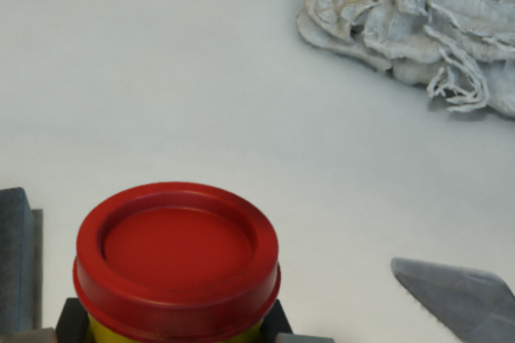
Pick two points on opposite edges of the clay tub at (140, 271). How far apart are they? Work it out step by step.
True span ~ 4.1 cm
Edges: (75, 291), (278, 291)
Span in the image = 278 - 75 = 203 px
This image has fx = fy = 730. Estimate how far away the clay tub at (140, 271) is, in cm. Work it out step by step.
Distance from the camera = focal length * true span / span in the image = 730 * 4.1 / 203 = 14.7 cm
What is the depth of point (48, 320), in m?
0.325
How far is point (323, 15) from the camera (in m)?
0.445
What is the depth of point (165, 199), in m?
0.168
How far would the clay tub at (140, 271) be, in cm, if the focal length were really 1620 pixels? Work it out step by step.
Distance from the camera = focal length * true span / span in the image = 1620 * 4.1 / 203 = 32.7 cm
